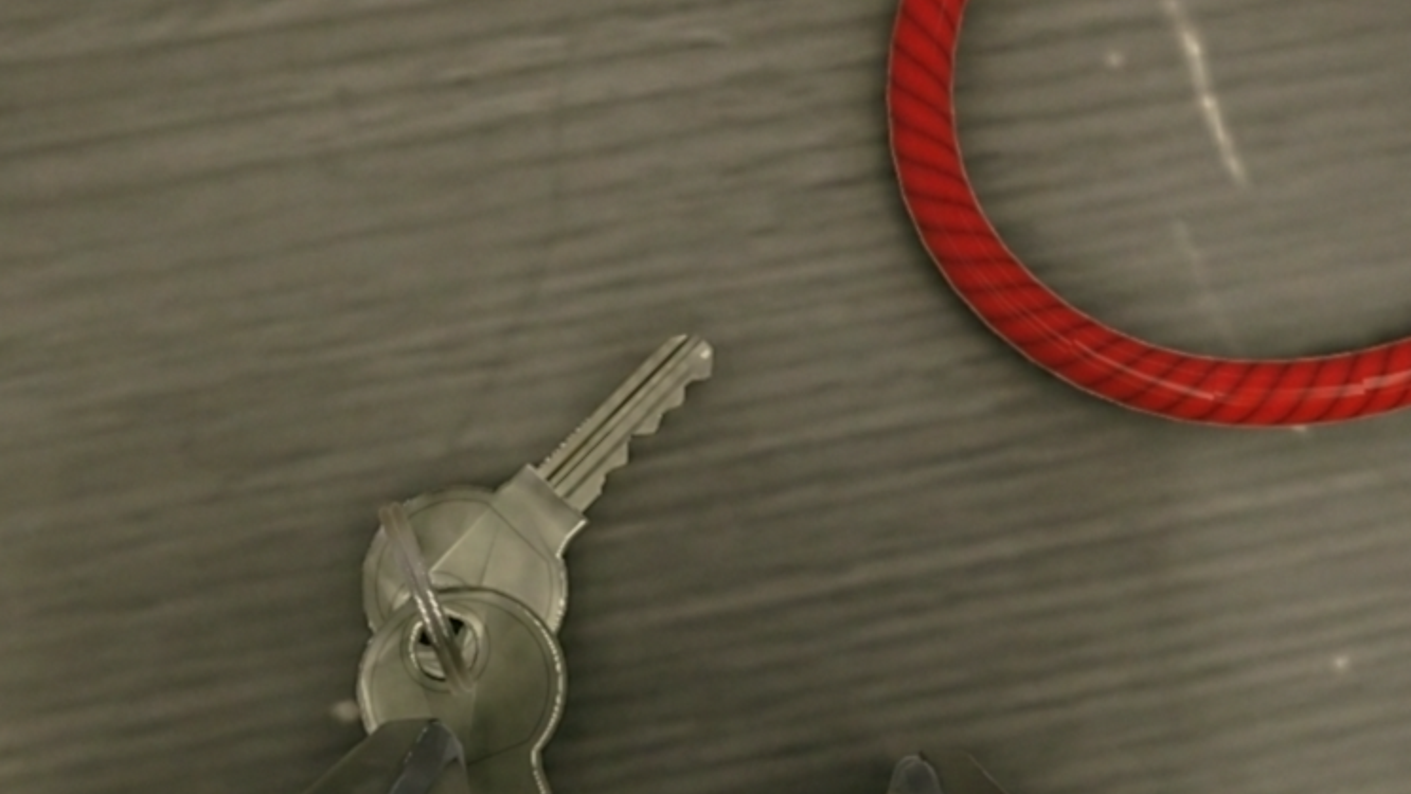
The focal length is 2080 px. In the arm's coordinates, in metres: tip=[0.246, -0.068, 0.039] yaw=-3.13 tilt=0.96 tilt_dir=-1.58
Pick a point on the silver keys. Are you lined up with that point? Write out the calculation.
Silver keys: pixel (502, 639)
Where the gripper would land if it went straight down: (669, 709)
Offset right in the picture ≈ -0.013 m
Offset up in the picture ≈ 0.005 m
Picture right, in the arm's axes = (cos(yaw), sin(yaw)) = (cos(-3.13), sin(-3.13)) = (-1.000, -0.012)
Picture up, in the arm's axes = (-sin(yaw), cos(yaw)) = (0.012, -1.000)
Move = offset right * picture right + offset up * picture up = -0.013 * (-1.000, -0.012) + 0.005 * (0.012, -1.000) = (0.013, -0.005) m
Target = tip + move = (0.246, -0.068) + (0.013, -0.005) = (0.259, -0.073) m
Length of the move = sqrt(0.013^2 + (-0.005)^2) = 0.014 m
Lined up (within 0.02 m)? 0.014 < 0.02, so yes
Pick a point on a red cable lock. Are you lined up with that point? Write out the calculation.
Red cable lock: pixel (928, 21)
Where the gripper would land if it went straight down: (669, 709)
Offset right in the picture ≈ 0.020 m
Offset up in the picture ≈ 0.055 m
Picture right, in the arm's axes = (cos(yaw), sin(yaw)) = (cos(-3.13), sin(-3.13)) = (-1.000, -0.012)
Picture up, in the arm's axes = (-sin(yaw), cos(yaw)) = (0.012, -1.000)
Move = offset right * picture right + offset up * picture up = 0.020 * (-1.000, -0.012) + 0.055 * (0.012, -1.000) = (-0.019, -0.055) m
Target = tip + move = (0.246, -0.068) + (-0.019, -0.055) = (0.227, -0.123) m
Length of the move = sqrt((-0.019)^2 + (-0.055)^2) = 0.058 m
Lined up (within 0.02 m)? 0.058 >= 0.02, so no
